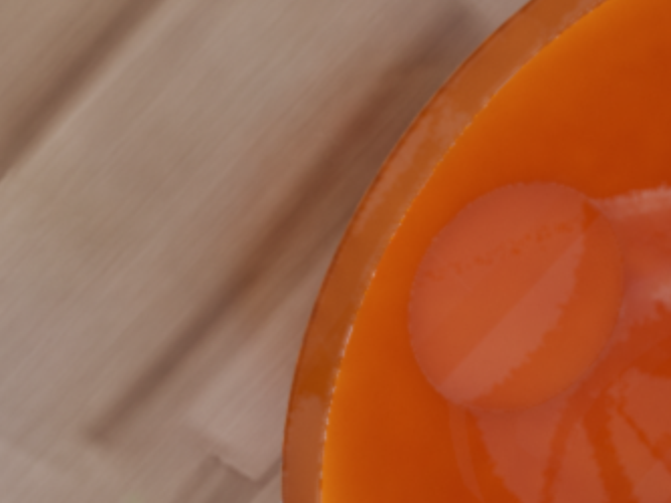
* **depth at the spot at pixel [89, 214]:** 16.5 centimeters
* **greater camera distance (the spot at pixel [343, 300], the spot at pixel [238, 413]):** the spot at pixel [238, 413]
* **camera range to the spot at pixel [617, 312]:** 22.1 centimeters
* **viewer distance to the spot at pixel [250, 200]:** 17.7 centimeters
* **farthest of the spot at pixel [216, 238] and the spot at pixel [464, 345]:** the spot at pixel [464, 345]
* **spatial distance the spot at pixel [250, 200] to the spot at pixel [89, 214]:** 5.1 centimeters
